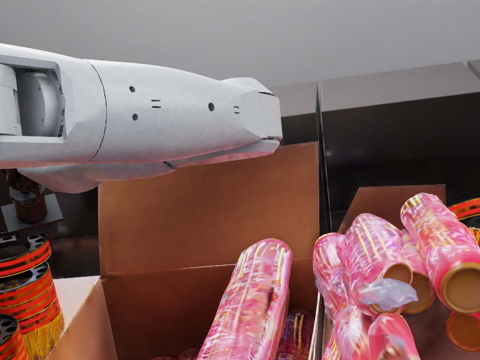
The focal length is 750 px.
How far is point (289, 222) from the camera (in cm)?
174.5
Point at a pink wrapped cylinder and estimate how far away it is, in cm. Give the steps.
Position in the image: (233, 328)
Edge pixels: (208, 332), (274, 352)
Span in pixels = sqrt((274 - 208)^2 + (352 - 332)^2) = 69 px
True span ≈ 12.4 cm
Depth = focal length * true span / span in pixels = 750 * 12.4 / 69 = 134.8 cm
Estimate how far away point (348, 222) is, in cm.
177.7
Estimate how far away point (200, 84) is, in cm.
88.0
